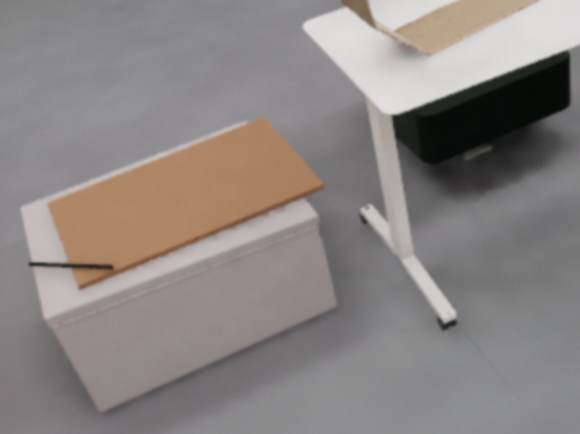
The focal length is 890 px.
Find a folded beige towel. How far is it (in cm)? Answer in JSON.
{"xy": [435, 30], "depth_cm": 235.8}
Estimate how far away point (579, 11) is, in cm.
232.4
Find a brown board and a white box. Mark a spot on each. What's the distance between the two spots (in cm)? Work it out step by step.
Brown board: pixel (112, 235), depth ~ 252.1 cm
White box: pixel (223, 282), depth ~ 249.1 cm
Gap across the image ~ 34.4 cm
Depth gap = 252.1 - 249.1 = 3.0 cm
Total distance = sqrt(gap across the image**2 + depth gap**2) = sqrt(34.4**2 + 3.0**2) = 34.5 cm
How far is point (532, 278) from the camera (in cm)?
269.4
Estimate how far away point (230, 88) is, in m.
3.89
